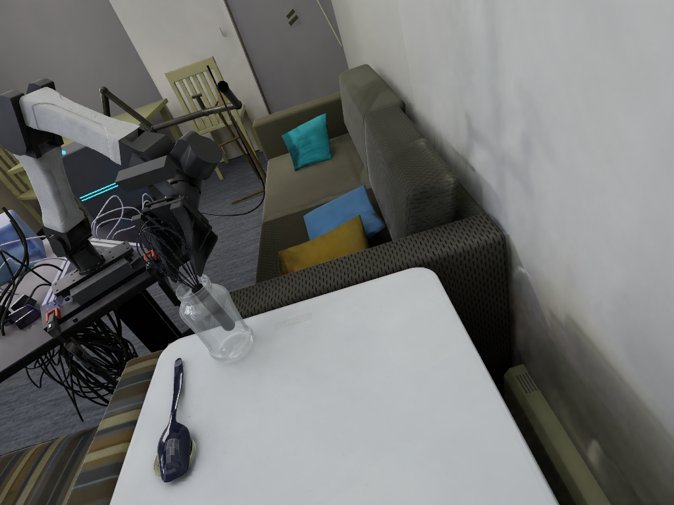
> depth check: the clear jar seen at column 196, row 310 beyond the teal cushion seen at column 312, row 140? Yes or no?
No.
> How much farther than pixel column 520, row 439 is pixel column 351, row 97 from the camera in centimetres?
123.5cm.
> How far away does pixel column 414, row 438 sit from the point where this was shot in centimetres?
52.0cm.
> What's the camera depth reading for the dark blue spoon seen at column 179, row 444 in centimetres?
58.7cm.
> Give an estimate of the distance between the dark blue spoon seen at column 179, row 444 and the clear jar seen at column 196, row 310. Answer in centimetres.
20.7cm.
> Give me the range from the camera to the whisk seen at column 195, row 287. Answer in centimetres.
65.3cm.
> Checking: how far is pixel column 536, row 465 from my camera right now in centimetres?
45.5cm.
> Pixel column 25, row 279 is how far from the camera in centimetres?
116.8cm.
